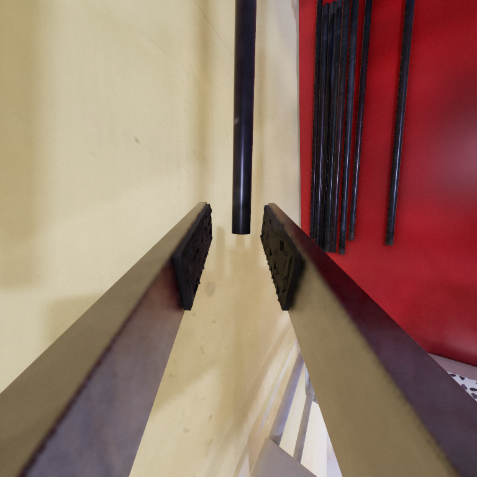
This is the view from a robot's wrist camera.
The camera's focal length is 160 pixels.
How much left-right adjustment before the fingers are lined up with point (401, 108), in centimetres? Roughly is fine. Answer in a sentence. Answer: It's 29 centimetres right.
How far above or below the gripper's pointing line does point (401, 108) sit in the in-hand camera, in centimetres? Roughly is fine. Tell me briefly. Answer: 11 centimetres up in the tool frame.
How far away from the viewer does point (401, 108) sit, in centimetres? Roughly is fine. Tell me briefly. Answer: Depth: 27 centimetres.
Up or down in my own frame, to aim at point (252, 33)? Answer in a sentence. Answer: Go up to aim at point (252, 33).
